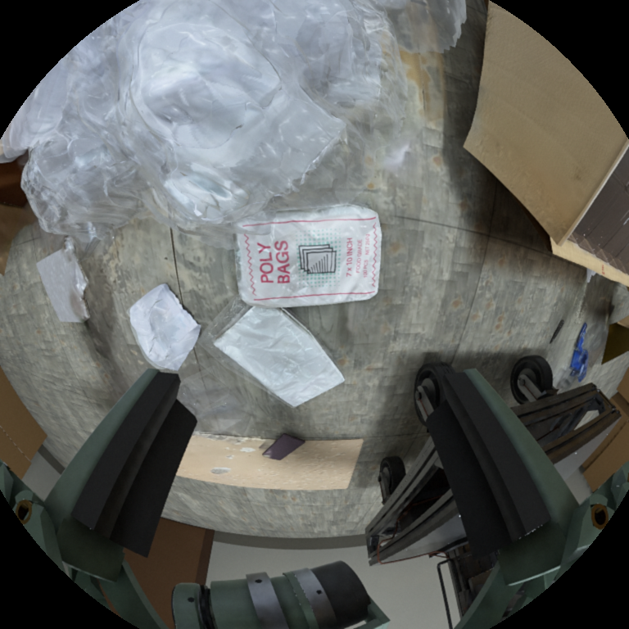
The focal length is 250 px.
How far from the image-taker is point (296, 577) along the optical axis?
4.19 inches

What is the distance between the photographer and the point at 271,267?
0.39m

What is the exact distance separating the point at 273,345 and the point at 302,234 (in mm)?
228

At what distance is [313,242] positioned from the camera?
379 millimetres

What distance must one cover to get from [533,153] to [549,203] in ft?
0.21

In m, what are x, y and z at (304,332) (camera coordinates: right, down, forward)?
(-0.019, 0.033, 0.465)

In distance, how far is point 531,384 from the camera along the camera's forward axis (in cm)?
45.8

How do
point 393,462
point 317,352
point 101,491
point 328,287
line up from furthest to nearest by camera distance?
point 393,462, point 317,352, point 328,287, point 101,491

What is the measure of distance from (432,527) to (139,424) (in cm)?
41.7

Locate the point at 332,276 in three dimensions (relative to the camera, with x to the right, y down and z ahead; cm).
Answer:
(3.1, -6.4, 41.2)

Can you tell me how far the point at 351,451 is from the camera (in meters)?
0.68

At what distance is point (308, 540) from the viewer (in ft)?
4.10

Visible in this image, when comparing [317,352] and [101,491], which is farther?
[317,352]

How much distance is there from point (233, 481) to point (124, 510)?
1.01 meters

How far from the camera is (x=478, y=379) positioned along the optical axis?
0.191ft

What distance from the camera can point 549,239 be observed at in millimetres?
218

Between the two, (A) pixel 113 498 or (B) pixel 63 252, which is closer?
(A) pixel 113 498
